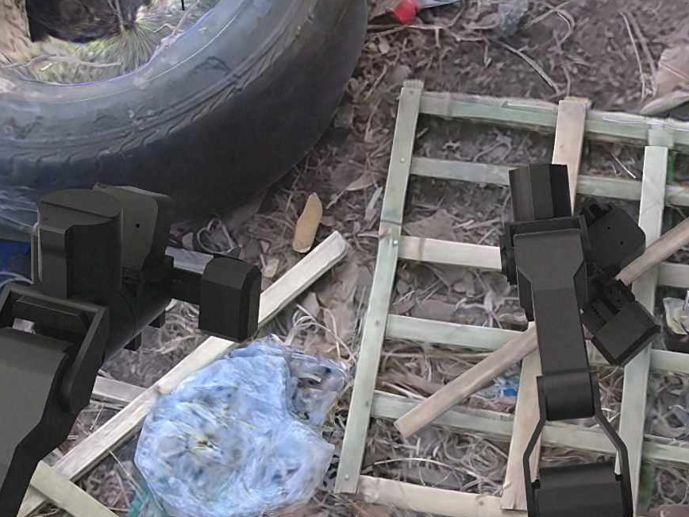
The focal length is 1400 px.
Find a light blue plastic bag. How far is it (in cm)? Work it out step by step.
Position in the image: (270, 451)
Opposite edges: (141, 432), (334, 447)
Span in the image = sqrt((334 - 141)**2 + (447 - 432)**2) = 194 px
Real span ~ 21.2 cm
Depth = focal length * real span / span in the image = 1400 * 21.2 / 194 = 153.0 cm
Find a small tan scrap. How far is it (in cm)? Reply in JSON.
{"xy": [300, 237], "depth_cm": 158.9}
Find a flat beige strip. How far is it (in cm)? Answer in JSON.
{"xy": [457, 394], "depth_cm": 145.0}
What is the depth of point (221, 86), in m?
1.457
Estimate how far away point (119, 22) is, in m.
1.684
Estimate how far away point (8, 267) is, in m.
1.605
